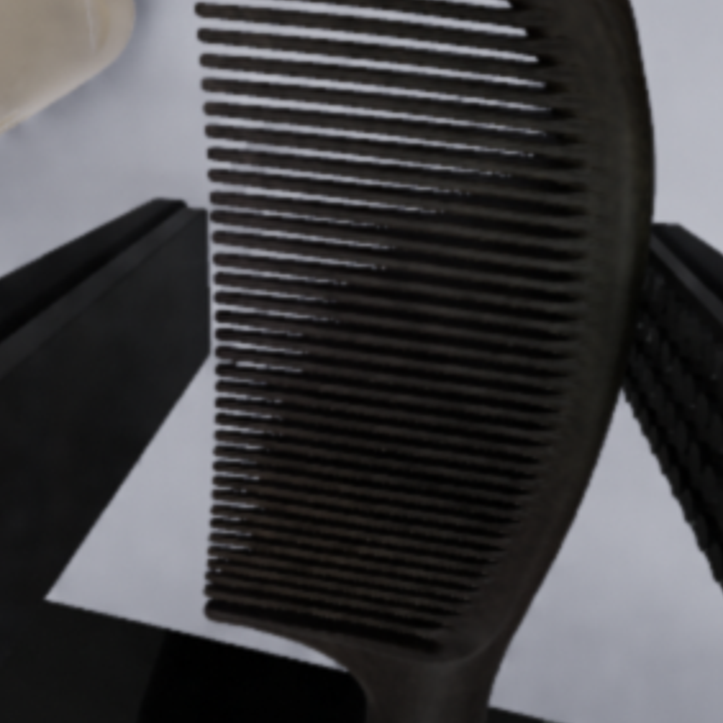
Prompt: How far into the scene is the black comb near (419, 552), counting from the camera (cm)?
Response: 11.9 cm

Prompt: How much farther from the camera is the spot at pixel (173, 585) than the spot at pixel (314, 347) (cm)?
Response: 22.7 cm

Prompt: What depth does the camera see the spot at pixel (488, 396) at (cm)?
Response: 10.2 cm

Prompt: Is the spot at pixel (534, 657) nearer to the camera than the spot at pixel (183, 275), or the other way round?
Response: the spot at pixel (183, 275)

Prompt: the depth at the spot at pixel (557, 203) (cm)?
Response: 8.7 cm

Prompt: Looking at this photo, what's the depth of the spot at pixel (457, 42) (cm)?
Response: 8.0 cm

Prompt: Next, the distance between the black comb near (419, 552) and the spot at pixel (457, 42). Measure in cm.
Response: 7.1 cm

